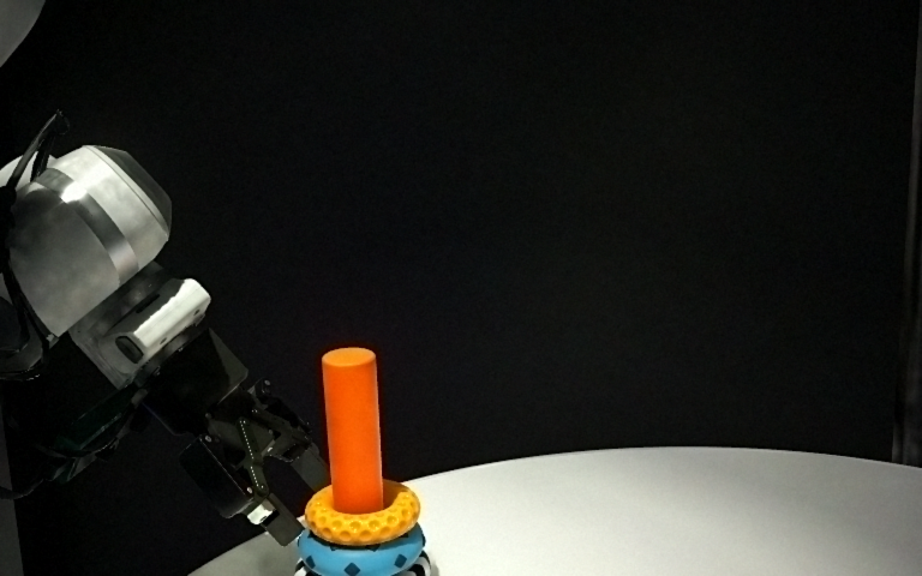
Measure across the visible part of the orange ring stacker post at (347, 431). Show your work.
True span ≈ 3.9 cm
Edges: (327, 433), (379, 429)
Span in pixels = √((379 − 327)² + (433 − 429)²) = 52 px
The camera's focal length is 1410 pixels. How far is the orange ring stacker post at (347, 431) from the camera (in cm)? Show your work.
Distance from the camera = focal length × true span ÷ span in pixels = 1410 × 3.9 ÷ 52 = 105.8 cm
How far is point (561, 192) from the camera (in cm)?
188.5
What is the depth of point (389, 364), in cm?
209.6
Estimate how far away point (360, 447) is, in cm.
105.2
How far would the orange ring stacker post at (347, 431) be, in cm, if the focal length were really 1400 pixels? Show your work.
Distance from the camera = focal length × true span ÷ span in pixels = 1400 × 3.9 ÷ 52 = 105.0 cm
